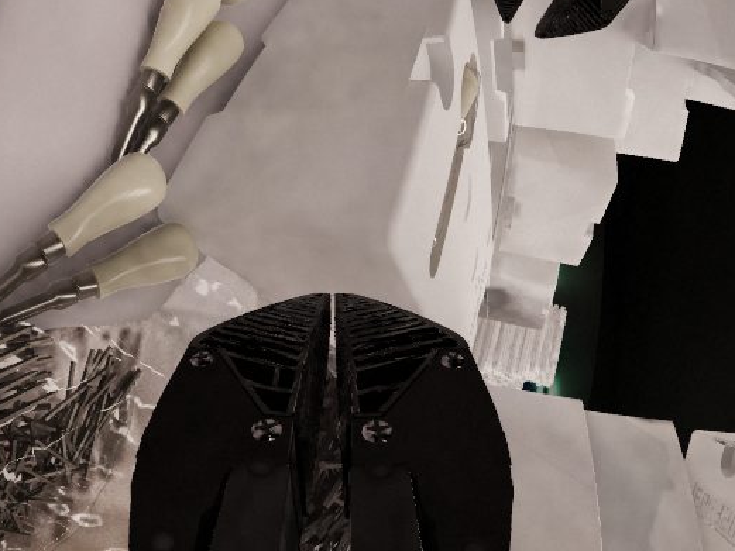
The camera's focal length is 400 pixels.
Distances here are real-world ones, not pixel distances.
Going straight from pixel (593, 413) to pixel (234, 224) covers 0.374 m.
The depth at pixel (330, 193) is 0.127 m.
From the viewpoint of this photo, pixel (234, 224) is 0.139 m away.
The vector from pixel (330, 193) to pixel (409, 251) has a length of 0.032 m.
